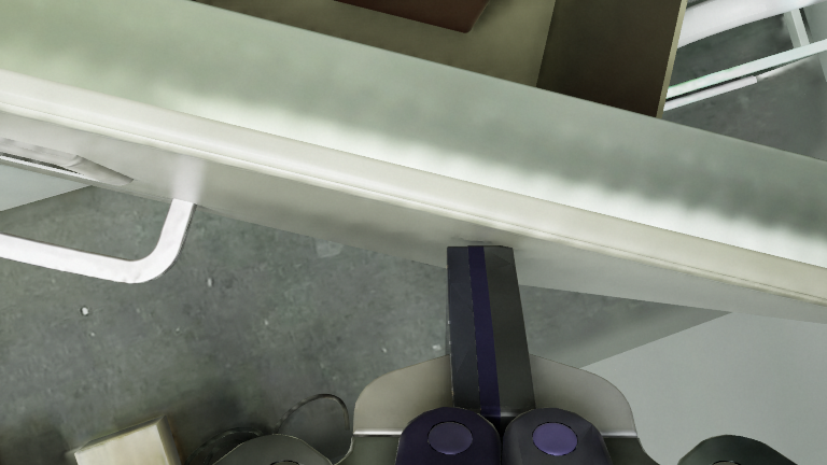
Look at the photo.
The point at (195,205): left or right of the hand?
=> Left, judging by the image.
Is the arm lined up on the point at (633,32), give or take 3 centimeters? (yes/no)
=> No.
left or right for the point at (53,249)
=> Left for the point at (53,249).
